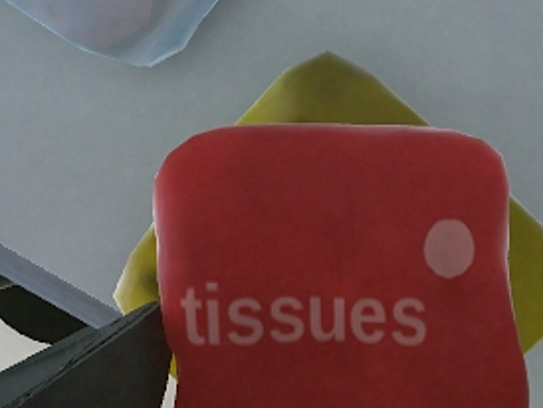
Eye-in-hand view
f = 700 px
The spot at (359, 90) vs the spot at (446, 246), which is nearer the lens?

the spot at (446, 246)

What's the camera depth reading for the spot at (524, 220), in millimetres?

around 183 mm

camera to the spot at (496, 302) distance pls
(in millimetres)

around 128 mm

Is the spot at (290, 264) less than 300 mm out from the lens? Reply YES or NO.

YES

